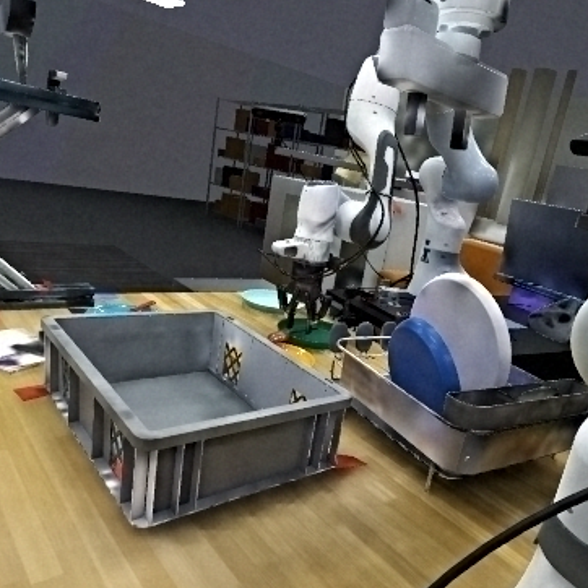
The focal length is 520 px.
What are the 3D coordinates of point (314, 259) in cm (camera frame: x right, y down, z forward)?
(5.5, -7.4, 119.4)

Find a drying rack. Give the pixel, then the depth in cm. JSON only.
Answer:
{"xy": [499, 421], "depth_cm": 66.0}

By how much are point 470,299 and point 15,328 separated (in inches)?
33.69

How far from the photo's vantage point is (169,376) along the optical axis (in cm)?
97.1

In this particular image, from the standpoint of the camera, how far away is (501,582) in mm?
547

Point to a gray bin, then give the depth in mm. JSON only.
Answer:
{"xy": [172, 382], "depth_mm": 948}

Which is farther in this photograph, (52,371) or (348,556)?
(52,371)

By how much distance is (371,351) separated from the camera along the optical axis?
1.268m

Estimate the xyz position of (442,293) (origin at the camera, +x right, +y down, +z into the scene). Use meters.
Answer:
(0.262, 0.001, 0.879)

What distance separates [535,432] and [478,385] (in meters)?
0.141

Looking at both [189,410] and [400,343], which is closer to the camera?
[400,343]

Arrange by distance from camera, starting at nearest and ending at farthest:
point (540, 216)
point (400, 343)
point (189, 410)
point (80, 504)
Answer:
point (80, 504), point (400, 343), point (189, 410), point (540, 216)

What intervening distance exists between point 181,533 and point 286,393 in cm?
27.9

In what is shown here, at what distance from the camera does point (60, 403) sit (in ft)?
2.631

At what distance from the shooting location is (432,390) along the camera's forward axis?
72.0cm

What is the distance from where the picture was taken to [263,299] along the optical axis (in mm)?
1579

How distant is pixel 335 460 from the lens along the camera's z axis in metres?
0.719

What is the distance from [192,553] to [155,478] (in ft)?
0.293

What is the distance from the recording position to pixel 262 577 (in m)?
0.528
